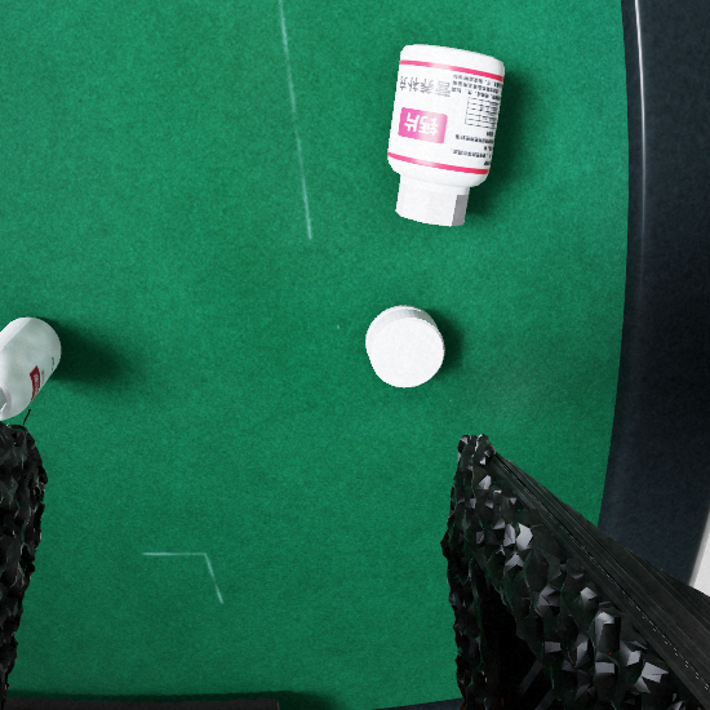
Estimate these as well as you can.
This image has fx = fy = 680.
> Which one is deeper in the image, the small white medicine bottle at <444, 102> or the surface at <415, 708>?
the surface at <415, 708>
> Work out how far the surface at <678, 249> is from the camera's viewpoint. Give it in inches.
10.2 inches
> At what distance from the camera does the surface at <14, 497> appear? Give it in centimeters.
8.3 centimeters
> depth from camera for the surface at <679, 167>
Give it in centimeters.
24.5 centimeters
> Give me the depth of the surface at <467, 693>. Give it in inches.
3.4 inches
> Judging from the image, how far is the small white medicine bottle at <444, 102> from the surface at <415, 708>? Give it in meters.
0.330 meters
